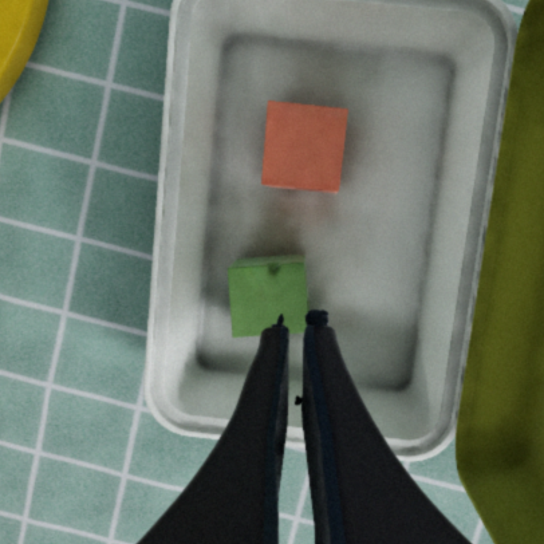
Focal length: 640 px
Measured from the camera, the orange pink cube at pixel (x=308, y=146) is 27.0 centimeters away.
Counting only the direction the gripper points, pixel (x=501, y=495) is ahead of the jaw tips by 2.3 centimeters.
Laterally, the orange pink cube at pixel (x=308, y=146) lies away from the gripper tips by 0.7 centimeters right.
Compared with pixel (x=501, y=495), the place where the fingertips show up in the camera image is higher.
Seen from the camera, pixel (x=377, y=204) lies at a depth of 30.6 centimeters.
